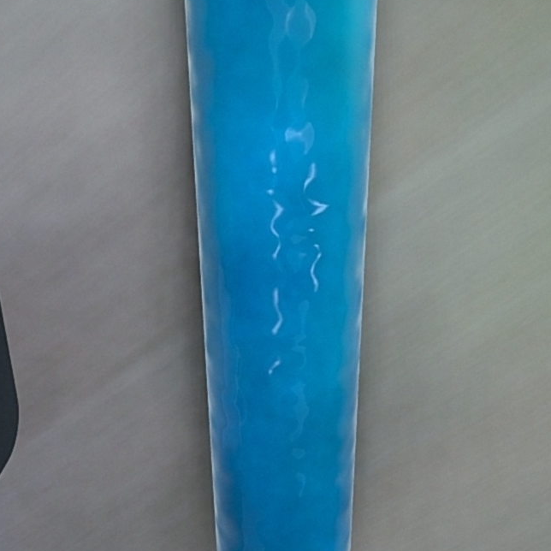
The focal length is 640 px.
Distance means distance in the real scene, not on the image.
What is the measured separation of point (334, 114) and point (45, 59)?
0.288 feet

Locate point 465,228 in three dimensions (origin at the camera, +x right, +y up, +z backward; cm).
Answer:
(5.9, 1.5, -19.8)

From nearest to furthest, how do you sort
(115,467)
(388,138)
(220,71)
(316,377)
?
(220,71)
(316,377)
(388,138)
(115,467)

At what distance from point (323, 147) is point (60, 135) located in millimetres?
85

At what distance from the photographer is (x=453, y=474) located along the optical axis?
0.234 meters

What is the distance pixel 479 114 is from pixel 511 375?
0.090 meters

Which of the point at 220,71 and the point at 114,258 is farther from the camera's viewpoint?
the point at 114,258

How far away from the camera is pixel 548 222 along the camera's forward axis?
0.649 feet

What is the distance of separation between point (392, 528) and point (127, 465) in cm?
10.3

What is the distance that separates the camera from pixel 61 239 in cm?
19.7

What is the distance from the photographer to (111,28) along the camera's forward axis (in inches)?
6.87

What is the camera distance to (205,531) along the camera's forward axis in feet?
0.797

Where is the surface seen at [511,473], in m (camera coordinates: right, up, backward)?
(0.087, -0.073, -0.234)

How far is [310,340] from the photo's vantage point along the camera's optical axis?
0.162 m

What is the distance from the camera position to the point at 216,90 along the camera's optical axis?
0.469ft

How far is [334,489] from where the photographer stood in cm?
18.6

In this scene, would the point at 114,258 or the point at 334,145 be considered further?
the point at 114,258

